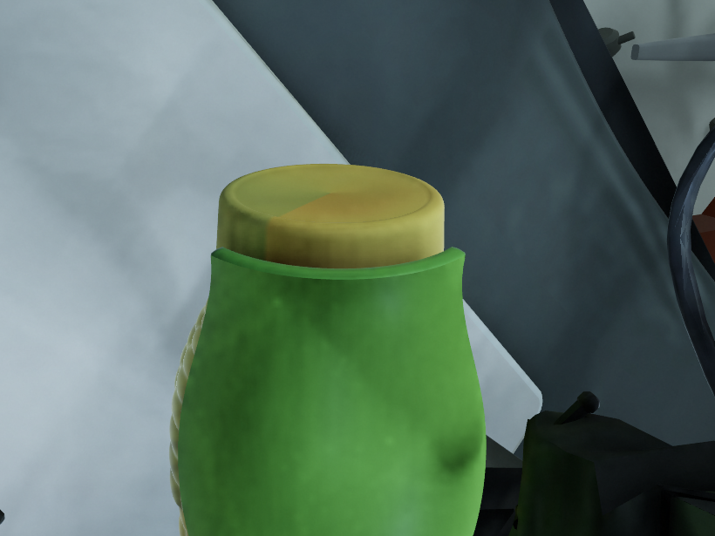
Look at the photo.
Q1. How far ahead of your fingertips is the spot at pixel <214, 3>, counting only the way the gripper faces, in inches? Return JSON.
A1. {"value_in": 5.0}

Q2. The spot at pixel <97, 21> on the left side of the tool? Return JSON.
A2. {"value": true}

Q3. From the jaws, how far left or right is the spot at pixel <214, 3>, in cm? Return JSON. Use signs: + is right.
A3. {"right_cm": -1.1}

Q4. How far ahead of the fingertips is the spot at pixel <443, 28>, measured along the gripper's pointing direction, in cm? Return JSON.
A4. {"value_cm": 18.2}

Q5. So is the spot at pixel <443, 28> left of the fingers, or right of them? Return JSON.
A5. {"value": "right"}

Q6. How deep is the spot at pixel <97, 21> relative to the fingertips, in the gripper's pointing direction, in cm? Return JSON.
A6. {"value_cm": 11.0}

